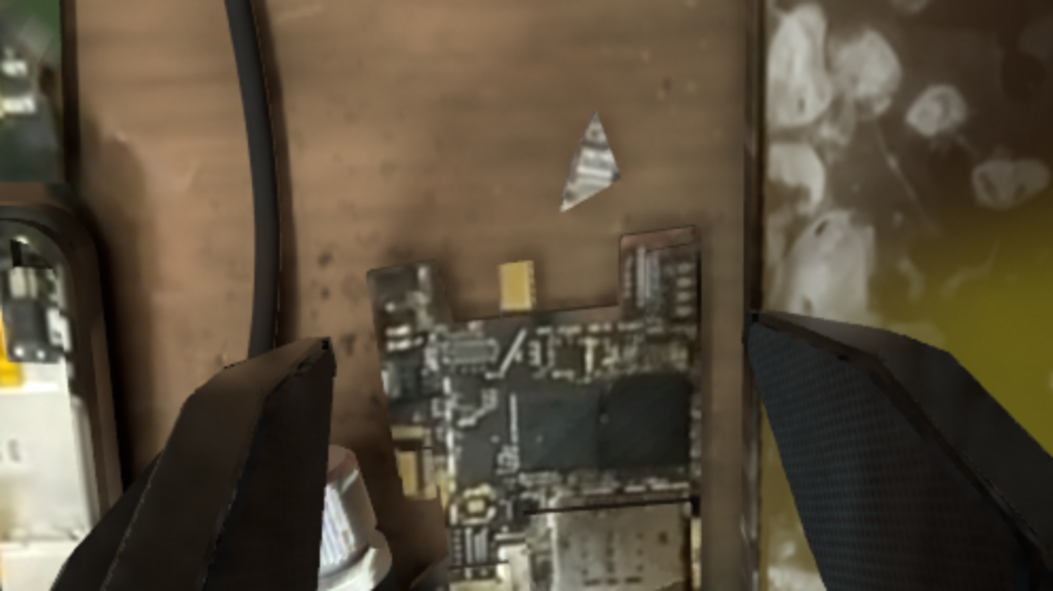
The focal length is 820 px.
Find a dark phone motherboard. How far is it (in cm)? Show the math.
Location: (615, 462)
Edges: (402, 485), (701, 445)
Apparent size = √((701 - 402)² + (485 - 445)²) = 302 px
Physical size ≈ 4.4 cm
Depth = focal length × physical size / apparent size = 820 × 4.4 / 302 = 11.9 cm
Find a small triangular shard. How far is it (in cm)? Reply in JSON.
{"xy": [602, 166], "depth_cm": 11.2}
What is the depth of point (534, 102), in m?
0.11
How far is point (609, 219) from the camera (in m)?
0.12
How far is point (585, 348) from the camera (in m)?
0.12
